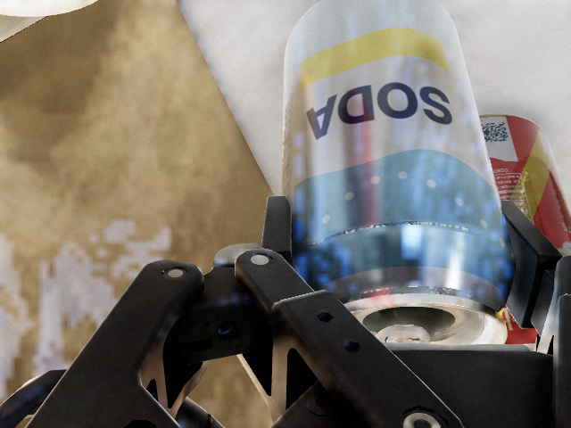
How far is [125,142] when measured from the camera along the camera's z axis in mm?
217

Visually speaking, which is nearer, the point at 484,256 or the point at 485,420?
the point at 485,420

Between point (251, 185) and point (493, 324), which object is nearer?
point (493, 324)

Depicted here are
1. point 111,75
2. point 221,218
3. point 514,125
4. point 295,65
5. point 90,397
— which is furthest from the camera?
point 221,218

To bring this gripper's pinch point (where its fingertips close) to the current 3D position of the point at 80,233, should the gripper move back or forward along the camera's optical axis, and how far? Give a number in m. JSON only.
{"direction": "forward", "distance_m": 0.035}

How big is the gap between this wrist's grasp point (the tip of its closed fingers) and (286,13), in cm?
10.6

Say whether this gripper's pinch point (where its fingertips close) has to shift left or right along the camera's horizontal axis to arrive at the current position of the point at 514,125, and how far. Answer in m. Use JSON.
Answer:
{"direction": "right", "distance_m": 0.077}

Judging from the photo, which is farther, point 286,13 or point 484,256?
point 286,13

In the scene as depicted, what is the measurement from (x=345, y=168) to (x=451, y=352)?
5.9 cm

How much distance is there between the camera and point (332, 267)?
13.4cm

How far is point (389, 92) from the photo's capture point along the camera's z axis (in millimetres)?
153

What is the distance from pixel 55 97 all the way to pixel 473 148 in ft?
0.459

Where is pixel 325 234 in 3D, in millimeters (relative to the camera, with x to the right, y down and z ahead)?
(10, 5, 136)

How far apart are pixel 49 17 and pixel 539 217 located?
0.661 ft

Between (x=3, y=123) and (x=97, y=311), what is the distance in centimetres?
8.1

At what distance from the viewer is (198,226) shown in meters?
0.266

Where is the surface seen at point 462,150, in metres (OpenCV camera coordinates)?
(0.048, -0.017, 0.147)

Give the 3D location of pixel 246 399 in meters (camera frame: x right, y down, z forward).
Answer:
(-0.022, 0.104, 0.306)

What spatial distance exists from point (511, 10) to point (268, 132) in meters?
0.127

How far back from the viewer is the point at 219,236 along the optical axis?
28.5cm

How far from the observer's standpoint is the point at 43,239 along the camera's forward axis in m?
0.196

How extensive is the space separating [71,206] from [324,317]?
0.452 ft

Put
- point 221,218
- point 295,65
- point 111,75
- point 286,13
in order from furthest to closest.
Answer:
point 221,218
point 286,13
point 111,75
point 295,65

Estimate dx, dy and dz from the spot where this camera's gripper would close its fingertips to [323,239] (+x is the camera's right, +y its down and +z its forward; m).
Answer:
(-0.022, 0.005, -0.038)

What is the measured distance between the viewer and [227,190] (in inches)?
11.24

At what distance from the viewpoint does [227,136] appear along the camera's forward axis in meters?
0.277

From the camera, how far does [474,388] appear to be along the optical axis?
0.091 metres
